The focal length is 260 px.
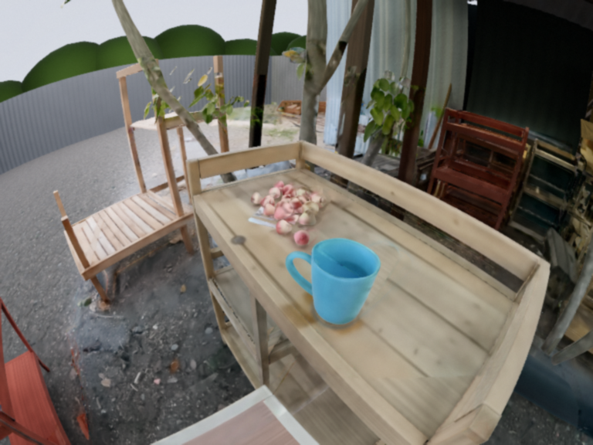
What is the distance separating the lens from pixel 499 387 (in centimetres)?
16.6

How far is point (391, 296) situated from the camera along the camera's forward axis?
1.382 feet

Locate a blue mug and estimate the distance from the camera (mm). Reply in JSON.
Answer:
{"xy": [345, 280], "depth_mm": 301}

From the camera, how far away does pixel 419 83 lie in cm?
127.6

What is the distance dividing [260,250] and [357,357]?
280 millimetres

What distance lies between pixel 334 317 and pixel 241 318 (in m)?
0.471

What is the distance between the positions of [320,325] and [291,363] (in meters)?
0.705

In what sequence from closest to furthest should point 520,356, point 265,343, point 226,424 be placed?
point 520,356 < point 226,424 < point 265,343

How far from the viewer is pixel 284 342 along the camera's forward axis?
675 mm

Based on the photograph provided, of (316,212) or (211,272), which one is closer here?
(316,212)

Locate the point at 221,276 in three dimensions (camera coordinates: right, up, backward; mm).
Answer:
(-266, -192, -885)

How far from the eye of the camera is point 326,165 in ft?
2.570

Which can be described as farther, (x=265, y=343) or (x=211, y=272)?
(x=211, y=272)

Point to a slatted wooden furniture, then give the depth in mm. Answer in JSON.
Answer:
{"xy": [103, 244], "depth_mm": 1253}

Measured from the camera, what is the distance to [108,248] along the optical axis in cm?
122.9

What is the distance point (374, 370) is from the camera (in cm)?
30.3

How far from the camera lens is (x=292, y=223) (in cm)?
60.4

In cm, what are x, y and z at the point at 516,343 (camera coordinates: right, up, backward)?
(25.7, -14.1, -20.6)

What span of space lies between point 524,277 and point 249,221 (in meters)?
0.618
